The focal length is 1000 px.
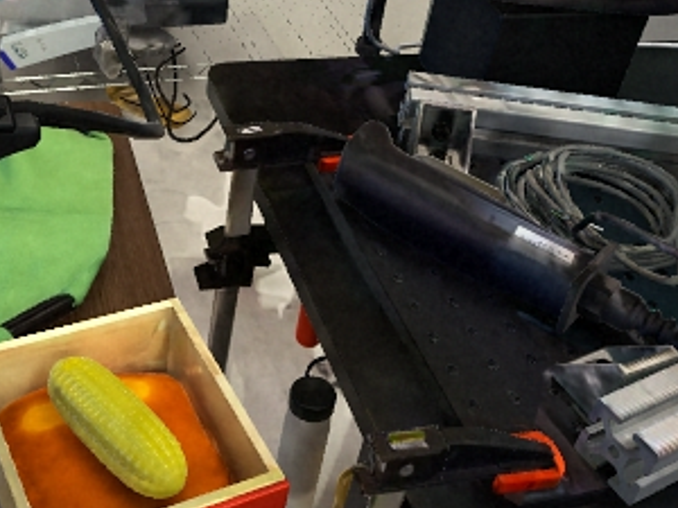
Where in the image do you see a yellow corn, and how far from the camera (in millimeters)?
[145, 468], 437 millimeters

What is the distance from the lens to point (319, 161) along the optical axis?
0.68m

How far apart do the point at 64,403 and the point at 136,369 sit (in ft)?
0.25

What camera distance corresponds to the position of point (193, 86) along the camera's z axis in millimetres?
2160

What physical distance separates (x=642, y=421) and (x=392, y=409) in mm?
126

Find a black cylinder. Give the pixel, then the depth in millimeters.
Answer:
(532, 272), 588 millimeters

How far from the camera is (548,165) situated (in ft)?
2.23

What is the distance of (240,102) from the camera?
2.484 ft

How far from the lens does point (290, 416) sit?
1.22 metres

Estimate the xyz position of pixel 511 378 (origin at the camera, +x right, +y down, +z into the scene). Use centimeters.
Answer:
(9.4, 6.9, 56.5)

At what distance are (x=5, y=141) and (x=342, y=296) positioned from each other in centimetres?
36.8

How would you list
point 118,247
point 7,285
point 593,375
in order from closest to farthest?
point 593,375, point 7,285, point 118,247

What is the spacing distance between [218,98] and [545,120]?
242mm

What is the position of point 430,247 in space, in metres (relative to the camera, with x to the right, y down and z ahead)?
(0.055, -0.004, 0.619)

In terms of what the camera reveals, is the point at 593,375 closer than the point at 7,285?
Yes

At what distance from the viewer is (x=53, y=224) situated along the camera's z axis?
2.220ft

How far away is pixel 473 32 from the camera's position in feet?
2.48

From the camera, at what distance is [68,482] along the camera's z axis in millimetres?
454
